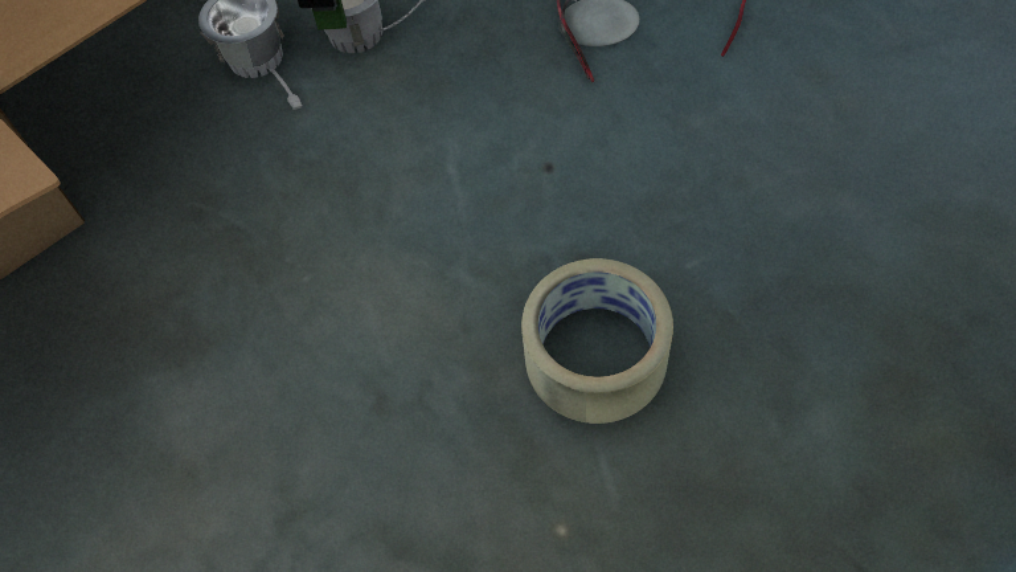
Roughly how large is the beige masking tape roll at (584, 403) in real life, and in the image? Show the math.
True span ≈ 11.0 cm
Opposite edges: (597, 258), (597, 423)
Span in the image = 423 - 258 = 165 px
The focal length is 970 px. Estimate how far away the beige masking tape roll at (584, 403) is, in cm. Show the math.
Distance from the camera = focal length * true span / span in the image = 970 * 11.0 / 165 = 64.7 cm
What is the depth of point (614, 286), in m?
0.662
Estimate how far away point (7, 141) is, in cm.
61.4
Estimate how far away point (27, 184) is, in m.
0.577
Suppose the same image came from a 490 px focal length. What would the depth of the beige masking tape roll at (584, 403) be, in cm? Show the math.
Distance from the camera = focal length * true span / span in the image = 490 * 11.0 / 165 = 32.7 cm
